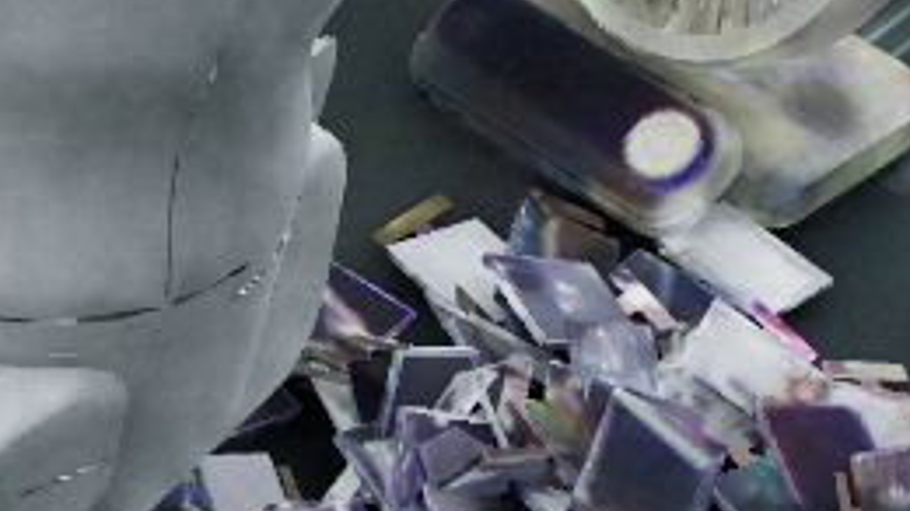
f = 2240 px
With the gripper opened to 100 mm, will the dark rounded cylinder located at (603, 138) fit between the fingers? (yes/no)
yes

